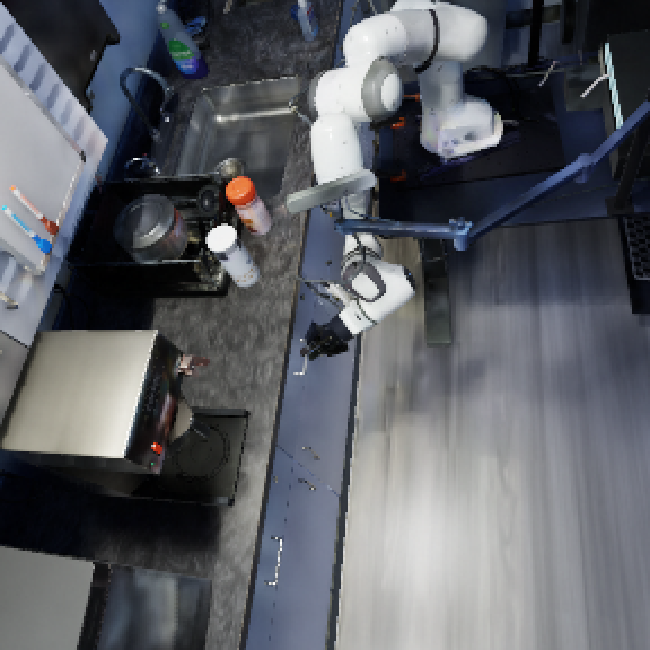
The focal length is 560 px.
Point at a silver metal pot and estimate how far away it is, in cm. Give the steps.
Position in the image: (156, 220)
Endpoints: (112, 229), (205, 229)
Size in pixels = 205 - 112 = 93 px
Actual size ≈ 22.8 cm
Distance from the camera = focal length * actual size / size in pixels = 560 * 22.8 / 93 = 137.3 cm
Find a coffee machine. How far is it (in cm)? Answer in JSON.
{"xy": [89, 384], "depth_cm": 92.7}
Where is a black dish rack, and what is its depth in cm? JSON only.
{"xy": [183, 280], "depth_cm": 145.6}
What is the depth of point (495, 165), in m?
1.55
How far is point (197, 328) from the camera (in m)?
1.48
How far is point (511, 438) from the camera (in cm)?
196.1
